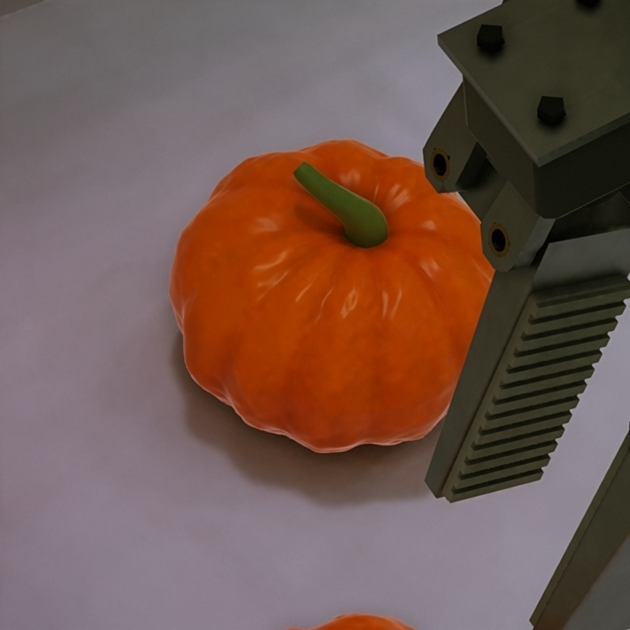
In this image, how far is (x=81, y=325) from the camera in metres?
0.536

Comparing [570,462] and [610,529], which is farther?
[570,462]

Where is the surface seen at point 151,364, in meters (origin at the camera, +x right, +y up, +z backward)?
(-0.043, -0.013, -0.530)

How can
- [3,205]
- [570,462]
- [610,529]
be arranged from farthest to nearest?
[3,205], [570,462], [610,529]

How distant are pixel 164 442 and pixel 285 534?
41 mm

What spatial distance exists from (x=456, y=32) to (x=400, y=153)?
0.308 metres

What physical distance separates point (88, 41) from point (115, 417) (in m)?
0.145

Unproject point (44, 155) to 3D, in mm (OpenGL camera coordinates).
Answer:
(-77, 45, -576)

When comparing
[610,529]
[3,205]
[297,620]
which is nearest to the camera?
[610,529]

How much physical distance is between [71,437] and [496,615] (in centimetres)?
11.5

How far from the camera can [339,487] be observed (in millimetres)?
510

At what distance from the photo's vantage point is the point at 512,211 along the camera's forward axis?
0.344 meters

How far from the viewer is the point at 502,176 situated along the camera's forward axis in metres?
0.353

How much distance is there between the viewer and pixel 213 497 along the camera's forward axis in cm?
50.3

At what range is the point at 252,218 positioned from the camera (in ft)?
1.627

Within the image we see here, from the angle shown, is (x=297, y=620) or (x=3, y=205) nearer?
(x=297, y=620)

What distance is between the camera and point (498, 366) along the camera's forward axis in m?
0.365

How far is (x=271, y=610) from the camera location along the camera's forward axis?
0.483m

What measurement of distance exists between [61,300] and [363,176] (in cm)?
9.1

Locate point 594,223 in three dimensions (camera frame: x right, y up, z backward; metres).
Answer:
(0.048, 0.016, -0.351)

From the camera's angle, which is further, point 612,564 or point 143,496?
point 143,496

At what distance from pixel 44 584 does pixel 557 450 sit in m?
0.138

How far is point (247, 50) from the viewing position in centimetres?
61.7
